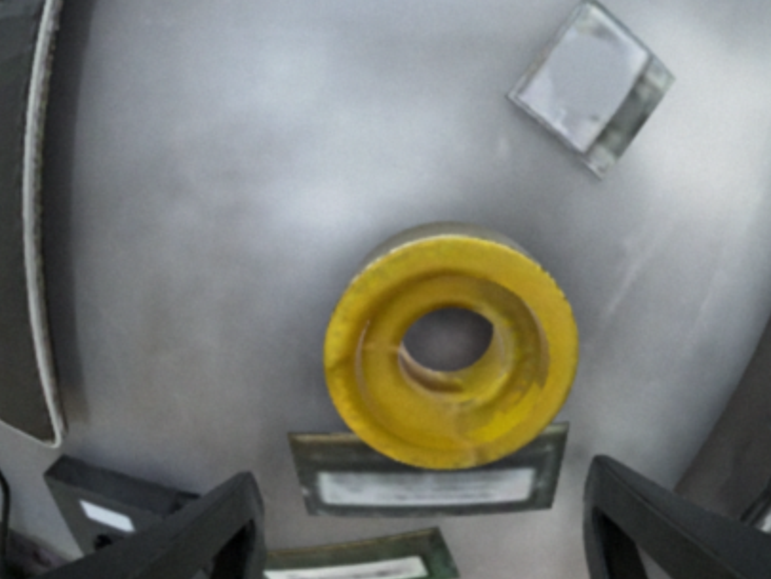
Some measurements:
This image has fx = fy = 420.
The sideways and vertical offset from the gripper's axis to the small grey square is 3 cm to the right and 8 cm up.
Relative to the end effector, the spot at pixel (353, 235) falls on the left.
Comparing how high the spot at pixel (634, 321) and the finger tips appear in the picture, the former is higher.
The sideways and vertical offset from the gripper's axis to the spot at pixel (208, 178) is 5 cm to the left and 7 cm up.
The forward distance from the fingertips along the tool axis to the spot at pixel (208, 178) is 1 cm.
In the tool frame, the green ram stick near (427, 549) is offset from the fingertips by 0 cm to the right, 3 cm down and 1 cm forward.
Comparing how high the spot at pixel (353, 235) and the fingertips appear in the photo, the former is higher.
